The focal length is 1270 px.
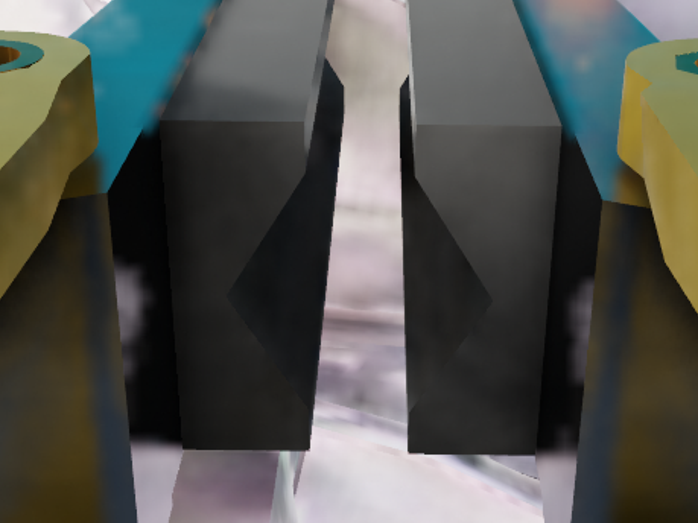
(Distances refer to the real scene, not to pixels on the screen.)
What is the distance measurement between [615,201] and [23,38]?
0.028 meters

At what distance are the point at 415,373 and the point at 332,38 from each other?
0.080 metres

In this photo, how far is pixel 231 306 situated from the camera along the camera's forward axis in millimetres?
70

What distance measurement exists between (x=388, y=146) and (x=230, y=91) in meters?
0.084

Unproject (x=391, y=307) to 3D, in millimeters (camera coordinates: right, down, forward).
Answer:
(5, 6, 163)

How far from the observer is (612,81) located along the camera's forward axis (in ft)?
0.230

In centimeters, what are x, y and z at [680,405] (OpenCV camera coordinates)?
(1.5, 0.6, 5.6)

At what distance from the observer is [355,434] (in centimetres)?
15.2

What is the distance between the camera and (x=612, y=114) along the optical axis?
0.064 meters

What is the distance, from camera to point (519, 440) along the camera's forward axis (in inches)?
2.89

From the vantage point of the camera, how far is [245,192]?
0.068 metres

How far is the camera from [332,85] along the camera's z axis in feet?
0.422

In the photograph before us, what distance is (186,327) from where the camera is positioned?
0.233 ft

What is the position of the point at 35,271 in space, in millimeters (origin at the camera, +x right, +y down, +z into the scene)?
(-13, 0, 54)

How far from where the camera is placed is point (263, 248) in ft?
0.265
